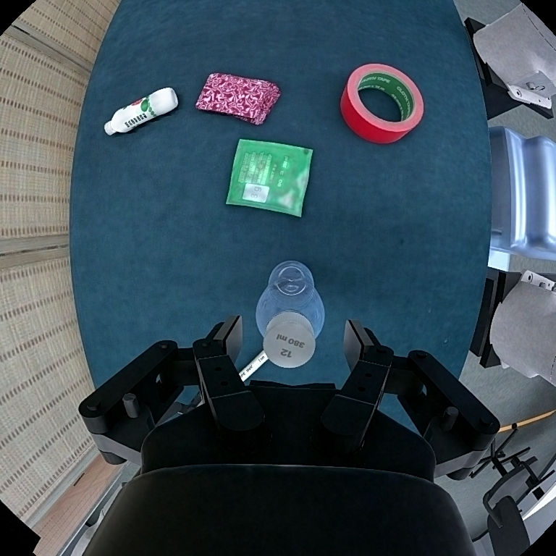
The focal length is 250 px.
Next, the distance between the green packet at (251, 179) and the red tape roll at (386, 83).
228 millimetres.
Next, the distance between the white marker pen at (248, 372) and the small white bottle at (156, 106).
396 millimetres.
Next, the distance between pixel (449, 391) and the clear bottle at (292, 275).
167 millimetres.
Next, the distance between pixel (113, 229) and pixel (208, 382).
361 millimetres.
